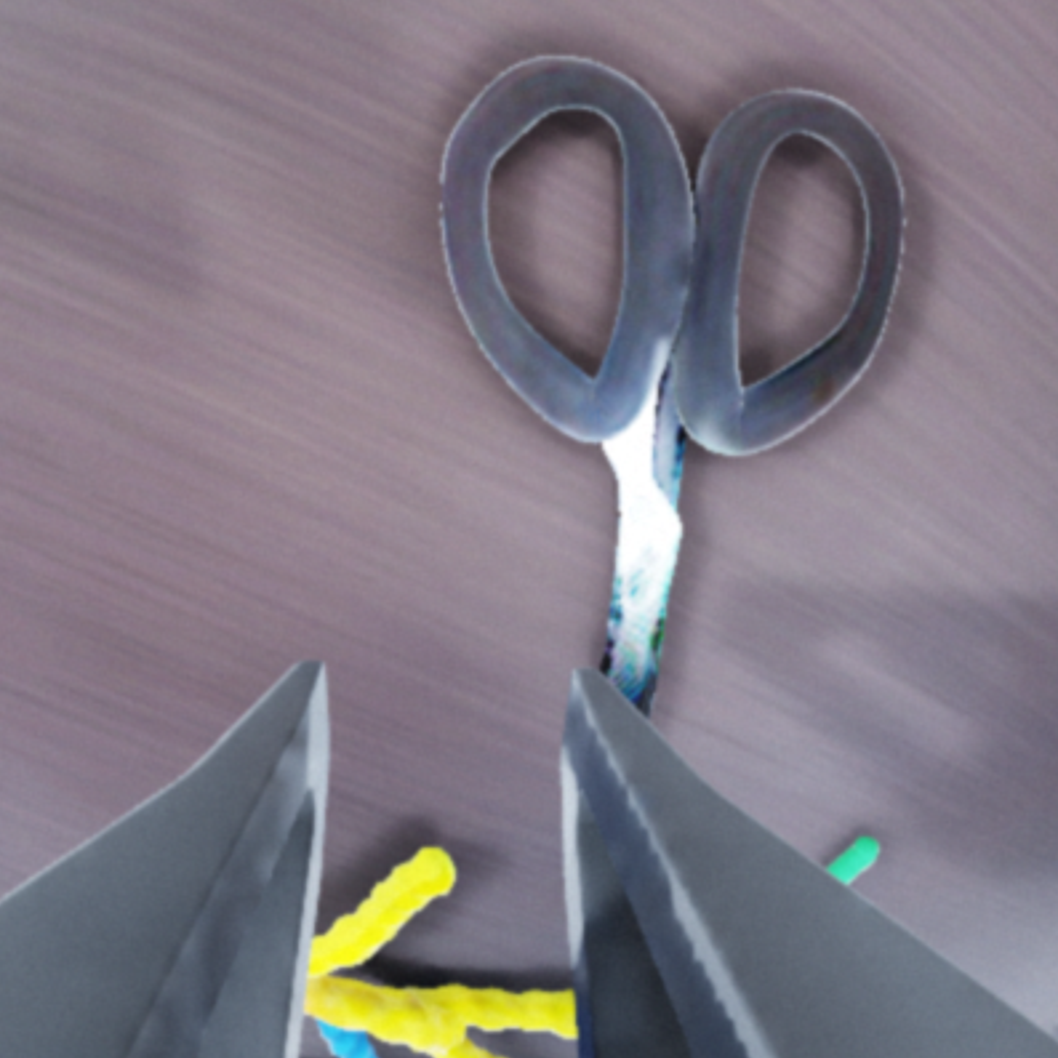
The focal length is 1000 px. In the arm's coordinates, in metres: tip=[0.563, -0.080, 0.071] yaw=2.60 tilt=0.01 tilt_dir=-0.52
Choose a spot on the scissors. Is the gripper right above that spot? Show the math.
Scissors: at (664, 259)
Where the gripper would land: (452, 485)
Offset right in the image ≈ 0.028 m
Offset up in the image ≈ 0.043 m
Image right, in the arm's axes = (cos(yaw), sin(yaw)) = (cos(2.60), sin(2.60)) = (-0.857, 0.516)
Image up, in the arm's axes = (-sin(yaw), cos(yaw)) = (-0.516, -0.857)
Move = offset right × image right + offset up × image up = 0.028 × (-0.857, 0.516) + 0.043 × (-0.516, -0.857) = (-0.046, -0.022) m
Goal = tip + move = (0.563, -0.080) + (-0.046, -0.022) = (0.517, -0.102) m
Length of the move = √((-0.046)² + (-0.022)²) = 0.051 m
Lined up (within 0.02 m)? 0.051 ≥ 0.02, so no
